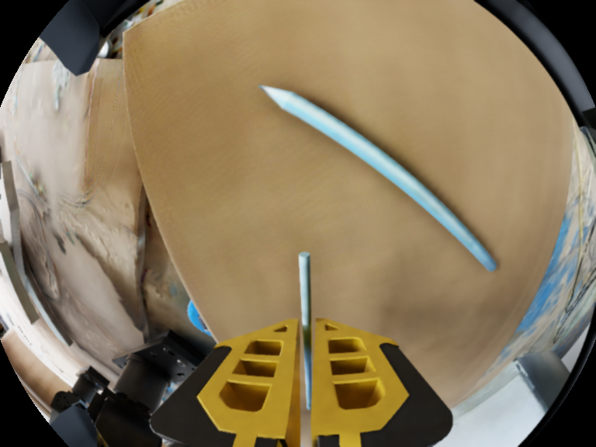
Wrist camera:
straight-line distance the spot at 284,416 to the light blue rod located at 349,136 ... 8 centimeters
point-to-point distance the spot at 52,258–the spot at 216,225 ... 29 centimeters
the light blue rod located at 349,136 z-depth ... 7 centimeters
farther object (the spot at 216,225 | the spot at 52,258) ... The spot at 52,258
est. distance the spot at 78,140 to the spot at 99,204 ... 6 centimeters
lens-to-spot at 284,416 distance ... 3 centimeters
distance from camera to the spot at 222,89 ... 7 centimeters
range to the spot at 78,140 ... 11 centimeters
